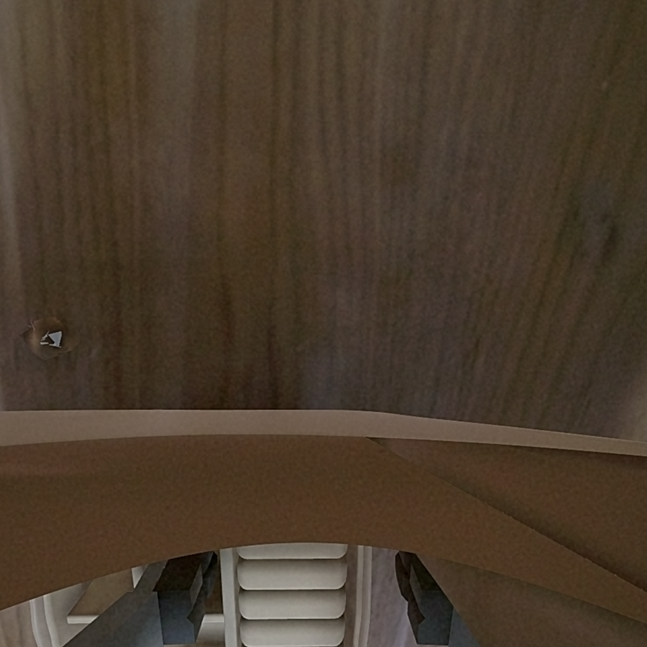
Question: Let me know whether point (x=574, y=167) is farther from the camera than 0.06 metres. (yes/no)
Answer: Yes.

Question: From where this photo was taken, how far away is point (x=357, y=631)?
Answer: About 0.075 metres.

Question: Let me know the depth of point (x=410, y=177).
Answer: About 0.087 metres.

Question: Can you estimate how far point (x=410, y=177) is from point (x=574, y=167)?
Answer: About 0.055 metres.

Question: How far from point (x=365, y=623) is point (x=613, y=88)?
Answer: About 0.185 metres.

